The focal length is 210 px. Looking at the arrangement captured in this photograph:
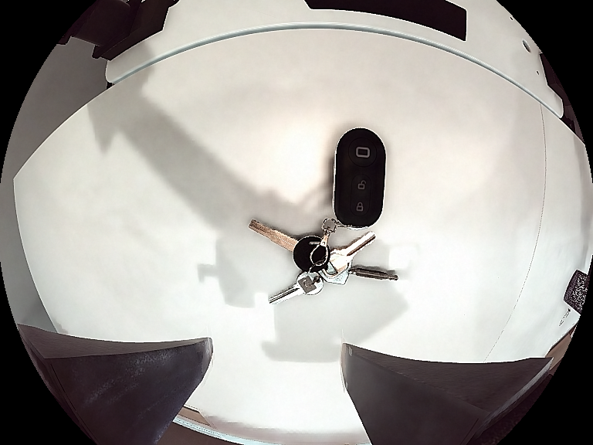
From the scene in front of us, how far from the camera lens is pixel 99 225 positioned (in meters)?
0.173

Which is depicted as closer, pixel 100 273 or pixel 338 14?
pixel 338 14

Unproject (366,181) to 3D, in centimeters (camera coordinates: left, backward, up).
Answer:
(-4.5, -12.7, 2.7)

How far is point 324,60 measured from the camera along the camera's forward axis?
0.120 m

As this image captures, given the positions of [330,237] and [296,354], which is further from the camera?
[296,354]

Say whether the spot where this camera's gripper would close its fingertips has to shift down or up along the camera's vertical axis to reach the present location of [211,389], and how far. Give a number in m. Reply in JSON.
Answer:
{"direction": "down", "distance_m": 0.198}

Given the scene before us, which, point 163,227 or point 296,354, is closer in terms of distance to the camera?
point 163,227

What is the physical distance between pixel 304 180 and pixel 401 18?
0.185 metres

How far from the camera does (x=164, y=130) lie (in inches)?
5.57

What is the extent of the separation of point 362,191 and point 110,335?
0.468 meters

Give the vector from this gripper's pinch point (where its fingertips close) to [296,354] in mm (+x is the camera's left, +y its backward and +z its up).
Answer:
(-10, -104, -78)

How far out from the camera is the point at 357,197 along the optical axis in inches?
5.10

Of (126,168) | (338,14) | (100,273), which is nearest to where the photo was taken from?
(338,14)

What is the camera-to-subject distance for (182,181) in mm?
151

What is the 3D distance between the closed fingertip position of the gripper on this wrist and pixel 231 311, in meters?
0.113

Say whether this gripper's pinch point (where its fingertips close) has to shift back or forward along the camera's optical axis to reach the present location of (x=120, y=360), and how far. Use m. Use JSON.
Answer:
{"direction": "back", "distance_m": 0.050}

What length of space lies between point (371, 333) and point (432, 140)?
0.180 meters

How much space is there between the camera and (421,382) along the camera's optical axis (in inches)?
1.10

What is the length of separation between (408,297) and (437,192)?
9.5cm

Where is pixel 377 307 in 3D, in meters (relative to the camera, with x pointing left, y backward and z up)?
(-0.072, -0.164, -0.076)

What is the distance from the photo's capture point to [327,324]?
6.76 inches

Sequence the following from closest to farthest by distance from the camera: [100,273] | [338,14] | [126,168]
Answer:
1. [338,14]
2. [126,168]
3. [100,273]

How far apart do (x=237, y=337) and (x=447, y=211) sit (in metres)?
0.232

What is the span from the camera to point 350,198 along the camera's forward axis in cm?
13.0

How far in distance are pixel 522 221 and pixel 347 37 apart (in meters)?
0.258

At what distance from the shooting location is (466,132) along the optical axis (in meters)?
0.121

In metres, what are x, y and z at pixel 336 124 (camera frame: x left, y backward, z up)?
(-0.028, -0.132, 0.069)
